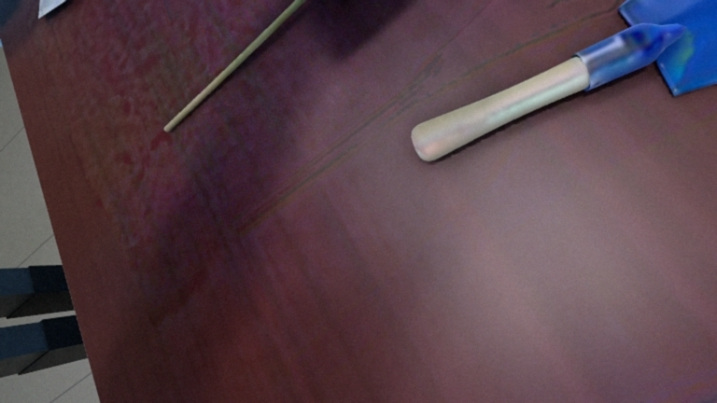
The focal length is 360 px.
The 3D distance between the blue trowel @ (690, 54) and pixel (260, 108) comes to 9.8in.
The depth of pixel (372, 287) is 8.5in.
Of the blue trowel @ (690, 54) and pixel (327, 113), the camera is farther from pixel (327, 113).
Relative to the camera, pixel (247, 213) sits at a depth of 10.1in.
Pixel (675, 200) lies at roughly 6.7in from the camera.
